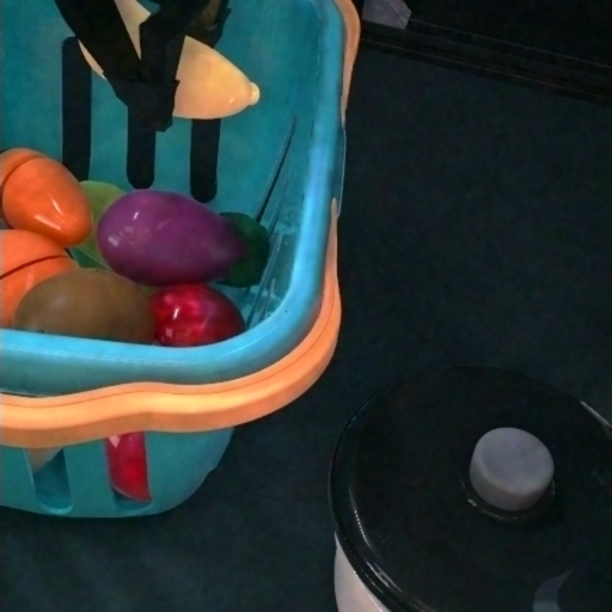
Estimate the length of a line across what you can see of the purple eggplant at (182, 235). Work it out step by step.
Physical size ≈ 3.6 cm
Edge pixels: (176, 284), (188, 197)
Apparent size = √((188 − 176)² + (284 − 197)²) = 88 px
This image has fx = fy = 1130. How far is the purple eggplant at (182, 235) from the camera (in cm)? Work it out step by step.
Depth = focal length × physical size / apparent size = 1130 × 3.6 / 88 = 46.2 cm
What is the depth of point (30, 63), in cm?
51.6
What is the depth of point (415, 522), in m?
0.364
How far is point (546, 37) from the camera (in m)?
0.682
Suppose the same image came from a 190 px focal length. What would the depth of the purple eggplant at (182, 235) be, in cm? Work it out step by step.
Depth = focal length × physical size / apparent size = 190 × 3.6 / 88 = 7.8 cm
